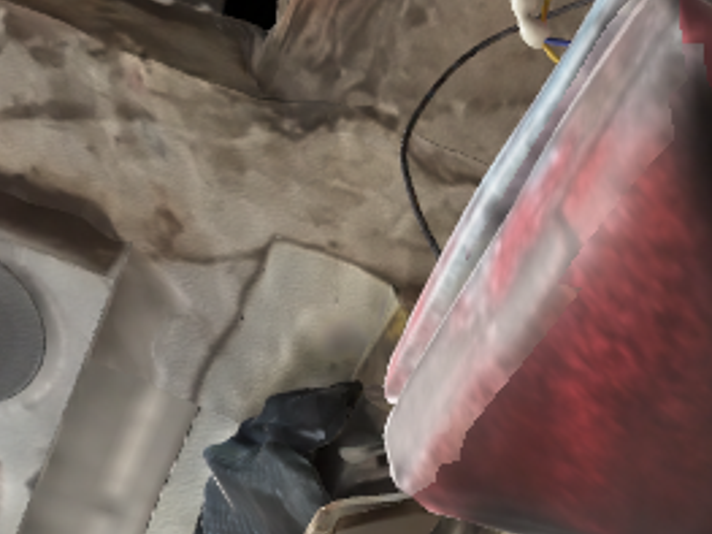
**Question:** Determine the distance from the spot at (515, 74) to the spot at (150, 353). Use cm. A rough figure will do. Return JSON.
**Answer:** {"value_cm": 27}

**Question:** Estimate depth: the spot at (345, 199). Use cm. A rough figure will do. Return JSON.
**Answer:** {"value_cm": 63}

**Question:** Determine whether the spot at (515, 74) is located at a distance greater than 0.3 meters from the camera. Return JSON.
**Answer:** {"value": true}

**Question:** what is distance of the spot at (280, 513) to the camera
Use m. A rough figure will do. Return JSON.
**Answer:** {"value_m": 0.58}

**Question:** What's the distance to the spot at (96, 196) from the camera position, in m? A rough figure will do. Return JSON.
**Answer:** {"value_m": 0.64}

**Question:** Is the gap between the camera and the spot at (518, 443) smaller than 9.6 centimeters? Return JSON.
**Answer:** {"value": false}

